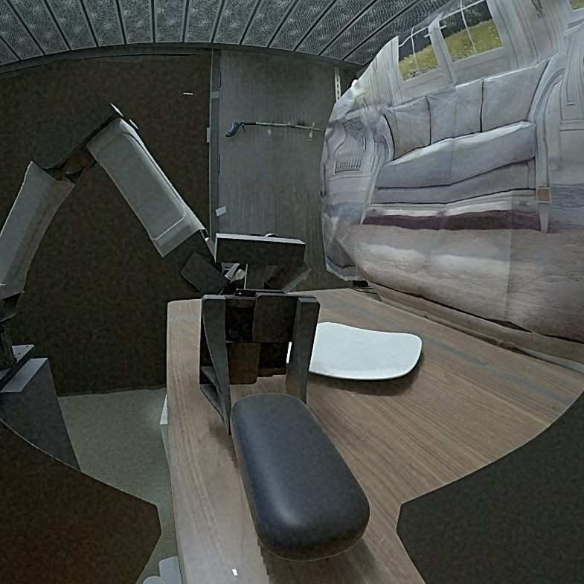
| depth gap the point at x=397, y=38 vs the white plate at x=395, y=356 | 10.1 inches |
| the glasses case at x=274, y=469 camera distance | 7.0 inches |
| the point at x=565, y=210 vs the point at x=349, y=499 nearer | the point at x=349, y=499 |
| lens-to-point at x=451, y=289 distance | 24.8 inches |
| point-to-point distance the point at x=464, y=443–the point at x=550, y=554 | 12.3 inches |
